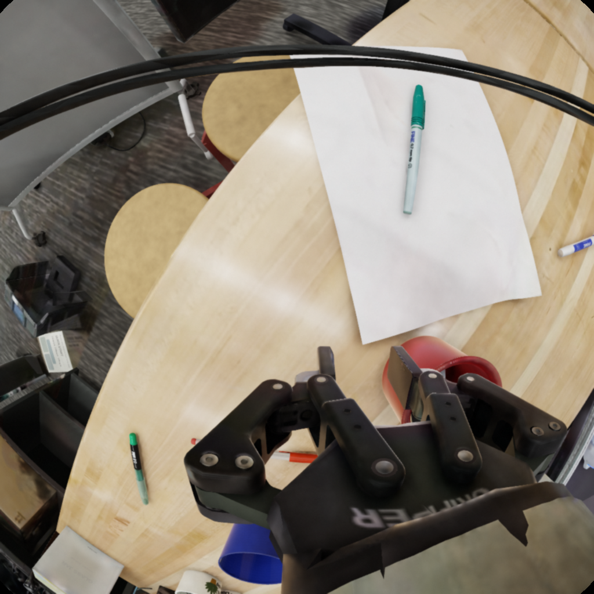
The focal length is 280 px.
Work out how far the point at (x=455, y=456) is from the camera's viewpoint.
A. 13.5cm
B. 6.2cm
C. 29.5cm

B

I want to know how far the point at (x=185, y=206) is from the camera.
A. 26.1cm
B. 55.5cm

B

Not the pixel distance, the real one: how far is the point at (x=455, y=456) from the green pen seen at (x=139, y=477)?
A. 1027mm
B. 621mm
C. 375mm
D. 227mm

C

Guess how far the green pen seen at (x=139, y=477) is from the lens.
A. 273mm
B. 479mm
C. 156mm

A

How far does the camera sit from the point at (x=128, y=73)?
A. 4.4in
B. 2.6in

B

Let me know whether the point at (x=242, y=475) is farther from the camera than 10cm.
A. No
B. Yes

A

